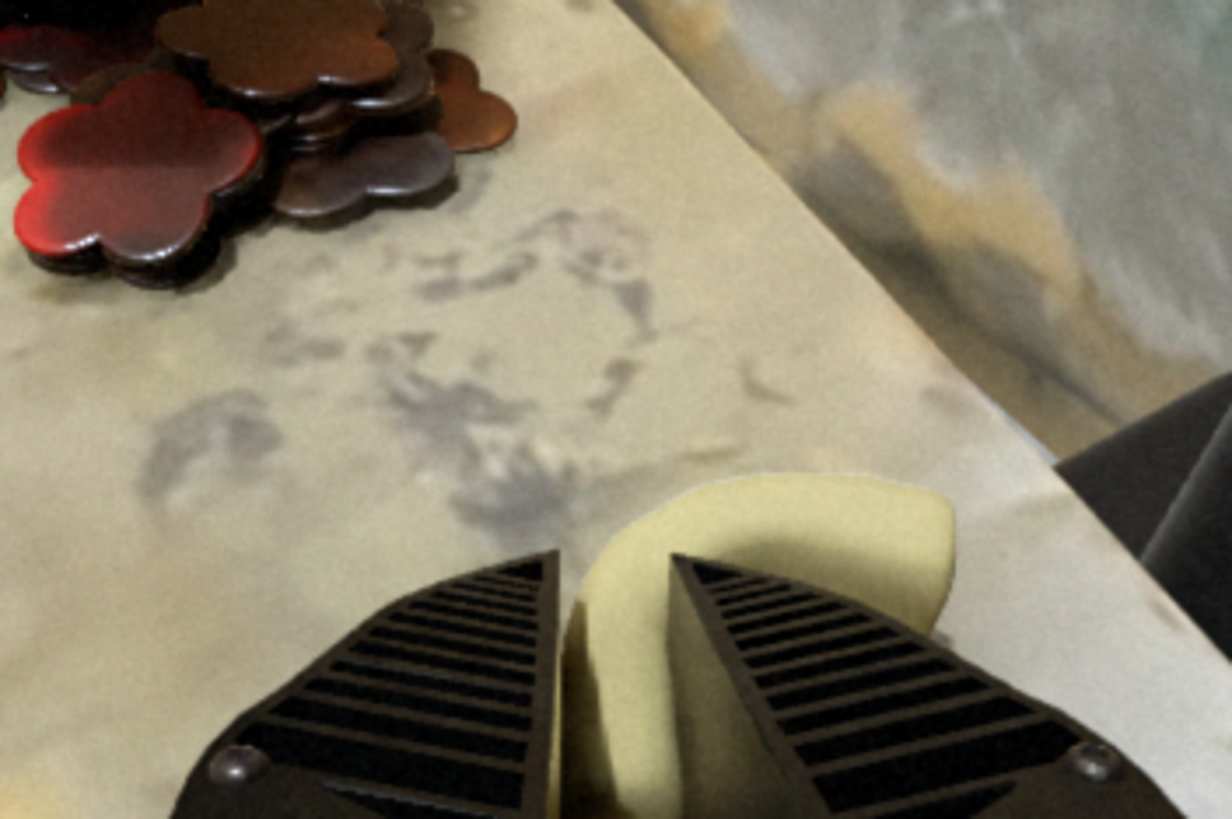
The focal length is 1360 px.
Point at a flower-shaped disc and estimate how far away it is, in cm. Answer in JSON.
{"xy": [383, 152], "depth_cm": 23.1}
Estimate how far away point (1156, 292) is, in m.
0.855
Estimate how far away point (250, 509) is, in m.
0.187
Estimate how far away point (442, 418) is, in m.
0.198
